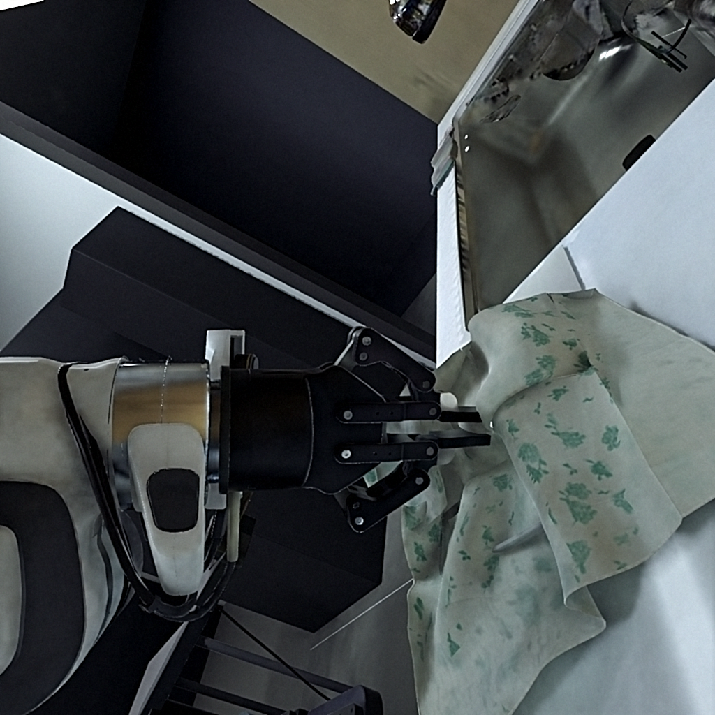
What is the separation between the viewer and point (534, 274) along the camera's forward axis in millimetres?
516

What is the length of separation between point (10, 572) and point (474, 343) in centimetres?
31.8

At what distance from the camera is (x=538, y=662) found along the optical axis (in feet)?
0.896

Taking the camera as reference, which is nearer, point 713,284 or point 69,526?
point 69,526

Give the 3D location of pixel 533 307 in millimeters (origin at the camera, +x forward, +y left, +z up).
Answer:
(380, -125, 36)

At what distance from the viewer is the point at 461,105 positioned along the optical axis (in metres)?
1.226

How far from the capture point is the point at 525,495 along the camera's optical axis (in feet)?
1.149

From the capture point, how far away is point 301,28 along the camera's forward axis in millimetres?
1242

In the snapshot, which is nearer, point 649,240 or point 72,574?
point 72,574

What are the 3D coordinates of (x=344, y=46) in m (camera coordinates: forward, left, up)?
(1.256, 0.030, 0.731)

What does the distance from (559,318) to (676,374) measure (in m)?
0.091

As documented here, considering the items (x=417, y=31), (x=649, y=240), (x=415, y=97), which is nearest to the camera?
(x=649, y=240)

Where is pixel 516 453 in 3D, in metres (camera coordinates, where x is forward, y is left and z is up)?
(0.315, -0.094, -0.057)

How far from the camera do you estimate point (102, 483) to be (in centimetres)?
25.6

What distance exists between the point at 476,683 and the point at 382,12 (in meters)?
1.316

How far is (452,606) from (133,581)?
0.190 metres

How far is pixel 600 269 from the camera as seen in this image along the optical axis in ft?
1.398

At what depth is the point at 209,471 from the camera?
0.294 meters

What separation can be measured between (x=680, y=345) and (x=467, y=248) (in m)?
0.490

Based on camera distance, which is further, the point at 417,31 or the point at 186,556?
the point at 417,31

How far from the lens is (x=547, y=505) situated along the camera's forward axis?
28.3 cm

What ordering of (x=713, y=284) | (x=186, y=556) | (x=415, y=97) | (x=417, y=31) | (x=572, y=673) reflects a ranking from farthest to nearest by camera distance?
(x=415, y=97) → (x=417, y=31) → (x=713, y=284) → (x=572, y=673) → (x=186, y=556)

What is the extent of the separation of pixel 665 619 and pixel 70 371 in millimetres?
320
